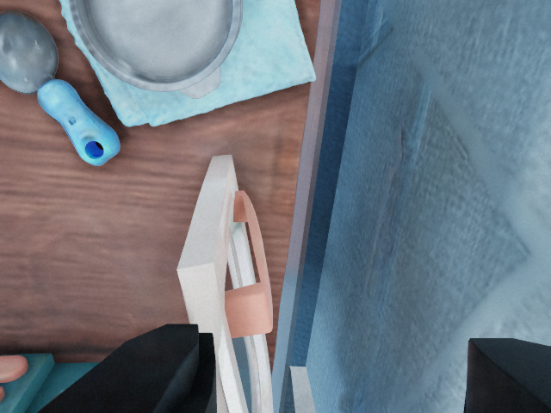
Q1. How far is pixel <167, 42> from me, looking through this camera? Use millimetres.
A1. about 185 millimeters

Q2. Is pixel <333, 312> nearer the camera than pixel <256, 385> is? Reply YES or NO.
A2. NO

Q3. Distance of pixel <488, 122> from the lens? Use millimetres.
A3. about 240 millimeters

